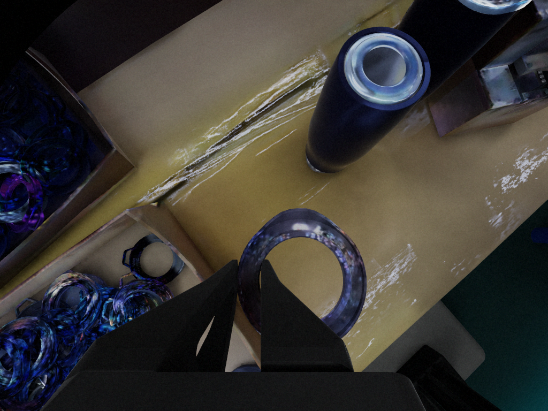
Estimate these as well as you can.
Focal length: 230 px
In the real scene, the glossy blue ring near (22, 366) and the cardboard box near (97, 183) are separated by 211 millimetres, point to point.
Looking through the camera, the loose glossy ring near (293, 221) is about 129 millimetres away.
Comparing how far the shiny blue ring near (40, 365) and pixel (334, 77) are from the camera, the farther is the shiny blue ring near (40, 365).
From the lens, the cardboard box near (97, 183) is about 274 millimetres away.
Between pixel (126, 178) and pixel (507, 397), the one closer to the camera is pixel (126, 178).
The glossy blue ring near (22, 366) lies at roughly 246 millimetres from the camera.
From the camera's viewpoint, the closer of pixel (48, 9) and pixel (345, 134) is pixel (48, 9).
